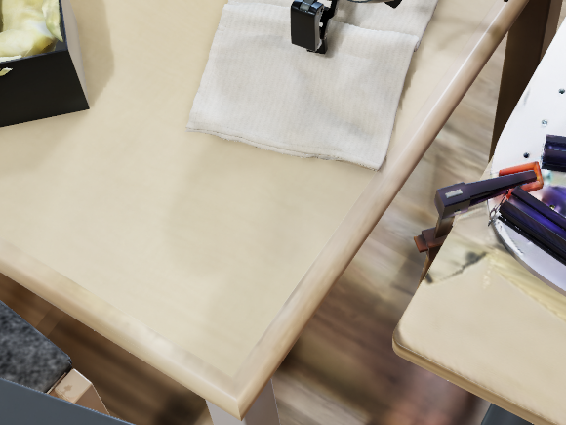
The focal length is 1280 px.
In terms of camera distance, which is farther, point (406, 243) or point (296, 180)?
point (406, 243)

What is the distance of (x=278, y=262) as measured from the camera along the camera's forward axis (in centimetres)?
123.9

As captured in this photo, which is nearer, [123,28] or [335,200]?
[335,200]

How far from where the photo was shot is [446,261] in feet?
3.866

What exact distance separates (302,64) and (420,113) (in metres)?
0.134

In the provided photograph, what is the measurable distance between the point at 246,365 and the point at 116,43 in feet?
1.304

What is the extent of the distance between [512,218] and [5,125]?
20.97 inches

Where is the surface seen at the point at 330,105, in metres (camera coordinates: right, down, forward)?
(0.049, -0.110, 1.311)

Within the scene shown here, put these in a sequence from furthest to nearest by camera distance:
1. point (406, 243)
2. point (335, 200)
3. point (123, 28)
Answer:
1. point (406, 243)
2. point (123, 28)
3. point (335, 200)

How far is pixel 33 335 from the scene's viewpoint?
5.129 feet

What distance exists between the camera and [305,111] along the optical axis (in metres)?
1.308

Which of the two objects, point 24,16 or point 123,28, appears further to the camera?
point 123,28

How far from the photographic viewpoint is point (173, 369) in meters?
1.201

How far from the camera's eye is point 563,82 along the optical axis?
124.5 centimetres

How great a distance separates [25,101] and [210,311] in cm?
29.2

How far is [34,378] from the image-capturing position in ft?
5.035

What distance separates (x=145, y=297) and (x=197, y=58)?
278 millimetres

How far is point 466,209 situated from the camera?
3.876ft

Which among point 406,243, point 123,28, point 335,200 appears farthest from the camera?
point 406,243

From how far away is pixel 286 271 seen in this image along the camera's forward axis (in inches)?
48.60

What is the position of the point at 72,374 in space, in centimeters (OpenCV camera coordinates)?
(-25.2, 19.4, 155.1)

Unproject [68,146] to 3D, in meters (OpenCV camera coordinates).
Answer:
(-0.220, -0.068, 1.317)

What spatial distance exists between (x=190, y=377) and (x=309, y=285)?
14.2 centimetres
